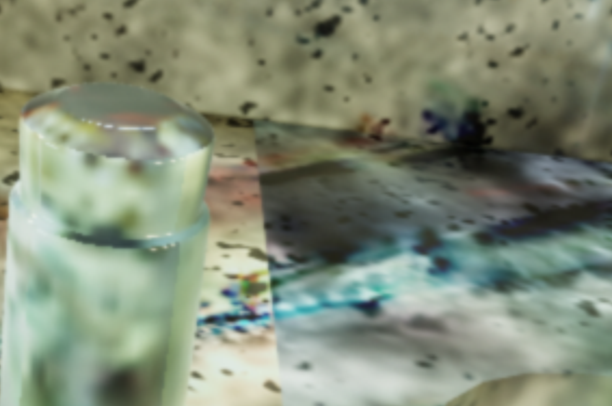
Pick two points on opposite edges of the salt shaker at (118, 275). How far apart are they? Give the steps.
Real span ≈ 4.3 cm
Edge pixels: (6, 268), (203, 282)
Span in pixels = √((203 − 6)² + (282 − 268)²) = 197 px
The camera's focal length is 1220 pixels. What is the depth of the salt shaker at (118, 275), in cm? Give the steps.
Distance from the camera = focal length × real span / span in pixels = 1220 × 4.3 / 197 = 26.6 cm
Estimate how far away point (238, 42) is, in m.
0.477
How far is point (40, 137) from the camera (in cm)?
25.0
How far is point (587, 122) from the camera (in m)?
0.494
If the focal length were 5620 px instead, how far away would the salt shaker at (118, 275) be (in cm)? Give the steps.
Distance from the camera = focal length × real span / span in pixels = 5620 × 4.3 / 197 = 122.7 cm
